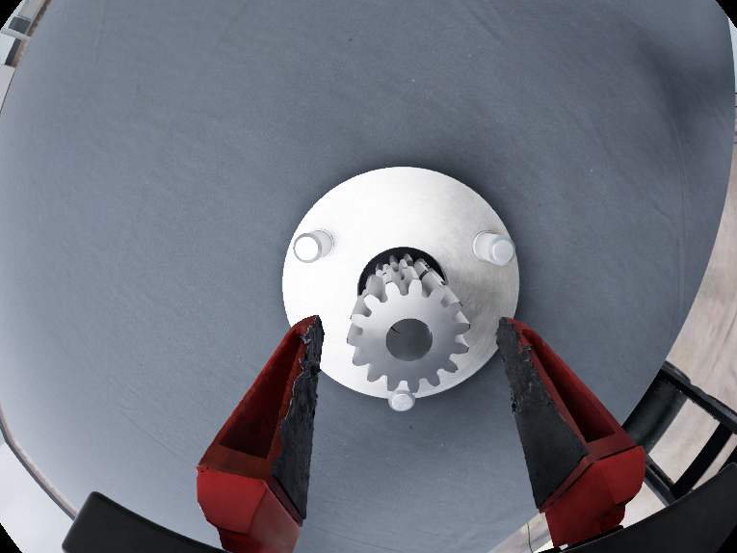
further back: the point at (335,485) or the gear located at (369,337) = the point at (335,485)
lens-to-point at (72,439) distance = 244 mm
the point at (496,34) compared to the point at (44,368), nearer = the point at (496,34)
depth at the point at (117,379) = 207 mm
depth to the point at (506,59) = 144 mm
